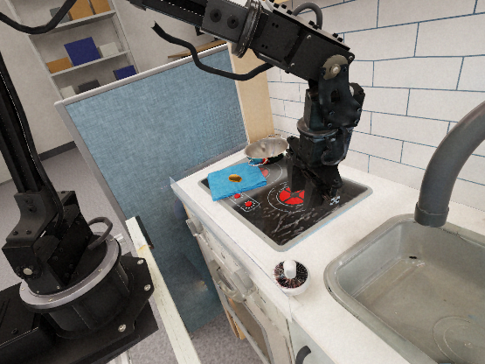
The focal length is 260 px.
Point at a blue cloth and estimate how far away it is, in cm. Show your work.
Pixel: (228, 187)
Edge pixels: (209, 187), (261, 171)
Size in pixels = sqrt((261 - 209)^2 + (187 - 171)^2) = 54 px
Physical size: about 11.0 cm
Distance from the camera = focal length * physical size / size in pixels = 260 * 11.0 / 54 = 53.0 cm
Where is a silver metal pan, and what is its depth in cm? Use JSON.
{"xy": [255, 150], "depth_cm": 60.5}
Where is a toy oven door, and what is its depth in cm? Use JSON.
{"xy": [260, 333], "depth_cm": 51.9}
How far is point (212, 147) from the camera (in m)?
0.72
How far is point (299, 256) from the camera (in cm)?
34.5
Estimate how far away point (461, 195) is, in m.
0.34
